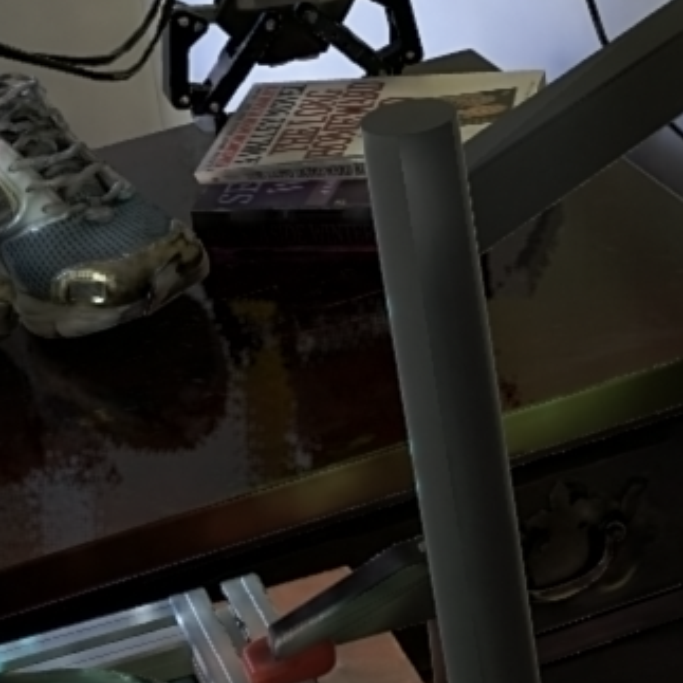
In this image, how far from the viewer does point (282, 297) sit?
58.52 inches

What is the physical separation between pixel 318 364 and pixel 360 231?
0.132 metres

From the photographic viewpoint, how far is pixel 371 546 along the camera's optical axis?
1347 mm

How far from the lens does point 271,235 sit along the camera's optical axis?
5.029 feet

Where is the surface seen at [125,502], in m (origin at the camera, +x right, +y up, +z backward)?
(-0.101, -0.075, -1.306)

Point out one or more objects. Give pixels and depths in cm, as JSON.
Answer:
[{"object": "drawer", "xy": [639, 485], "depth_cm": 138.7}]

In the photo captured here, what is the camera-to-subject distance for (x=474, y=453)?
724mm

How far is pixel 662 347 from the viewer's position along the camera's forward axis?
136.5 centimetres

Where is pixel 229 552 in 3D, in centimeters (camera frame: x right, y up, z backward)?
(-5.3, -10.0, -132.1)

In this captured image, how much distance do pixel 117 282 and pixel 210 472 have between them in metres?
0.143

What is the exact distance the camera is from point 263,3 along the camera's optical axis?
5.223ft

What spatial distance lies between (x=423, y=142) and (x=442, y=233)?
0.082ft

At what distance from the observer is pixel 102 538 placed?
127.9cm

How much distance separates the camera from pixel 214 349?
1440mm
